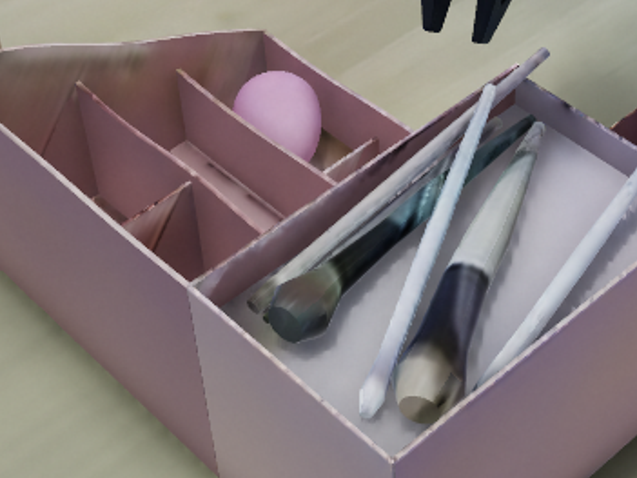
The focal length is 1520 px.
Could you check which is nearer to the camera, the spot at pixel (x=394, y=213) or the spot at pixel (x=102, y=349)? spot at pixel (x=394, y=213)
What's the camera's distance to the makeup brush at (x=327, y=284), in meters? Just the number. 0.512
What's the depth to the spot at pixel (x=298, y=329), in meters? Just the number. 0.505
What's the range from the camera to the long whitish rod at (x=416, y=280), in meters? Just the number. 0.517
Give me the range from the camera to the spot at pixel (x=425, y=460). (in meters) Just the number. 0.474
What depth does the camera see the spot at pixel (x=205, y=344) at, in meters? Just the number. 0.527
